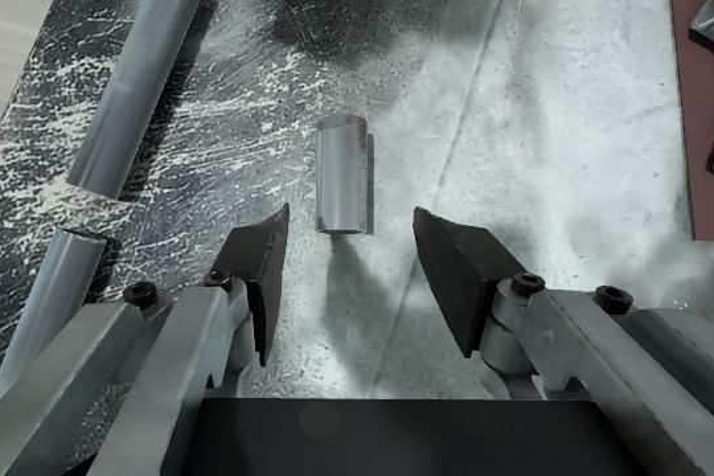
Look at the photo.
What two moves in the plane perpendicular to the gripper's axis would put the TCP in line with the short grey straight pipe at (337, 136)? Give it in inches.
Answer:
Go 0.1 inches left and 0.8 inches up.
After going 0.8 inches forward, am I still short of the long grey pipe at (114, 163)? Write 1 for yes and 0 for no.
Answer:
1
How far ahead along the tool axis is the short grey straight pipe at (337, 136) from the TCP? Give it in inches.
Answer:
Close to 1.7 inches.
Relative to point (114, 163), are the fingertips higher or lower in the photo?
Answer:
In the photo, the fingertips appear lower than point (114, 163).
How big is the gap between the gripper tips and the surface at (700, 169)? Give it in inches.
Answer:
The gap is 7.7 inches.
